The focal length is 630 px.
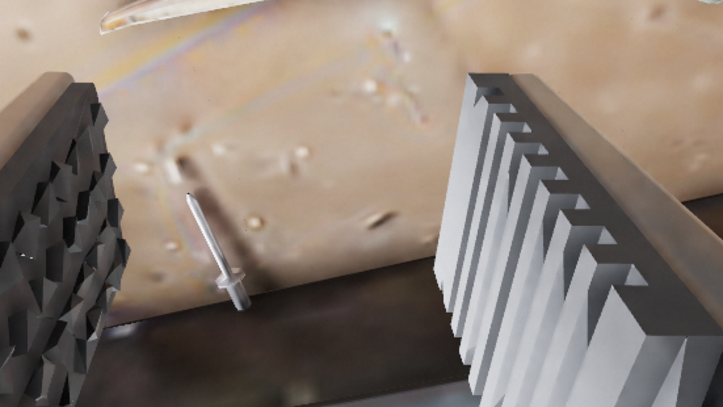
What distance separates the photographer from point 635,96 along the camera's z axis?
0.152 meters

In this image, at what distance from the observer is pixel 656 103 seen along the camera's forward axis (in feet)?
0.503

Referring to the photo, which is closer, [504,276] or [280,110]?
[504,276]

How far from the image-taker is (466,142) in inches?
2.53

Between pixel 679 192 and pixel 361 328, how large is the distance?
8.6 cm

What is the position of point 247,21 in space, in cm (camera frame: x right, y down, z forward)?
(-2.5, -3.8, 13.4)

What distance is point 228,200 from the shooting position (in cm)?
15.5

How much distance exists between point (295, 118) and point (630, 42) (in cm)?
7.4

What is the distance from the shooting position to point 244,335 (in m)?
0.156

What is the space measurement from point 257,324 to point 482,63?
0.082 metres

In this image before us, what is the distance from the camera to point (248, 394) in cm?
13.9

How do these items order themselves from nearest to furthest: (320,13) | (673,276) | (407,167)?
(673,276) < (320,13) < (407,167)

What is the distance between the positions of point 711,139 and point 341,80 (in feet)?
0.290

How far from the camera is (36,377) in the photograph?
0.043 m

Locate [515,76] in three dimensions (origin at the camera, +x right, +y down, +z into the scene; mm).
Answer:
(15, -12, 65)

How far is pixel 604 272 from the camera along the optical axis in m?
0.038

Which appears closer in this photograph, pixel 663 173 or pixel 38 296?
pixel 38 296
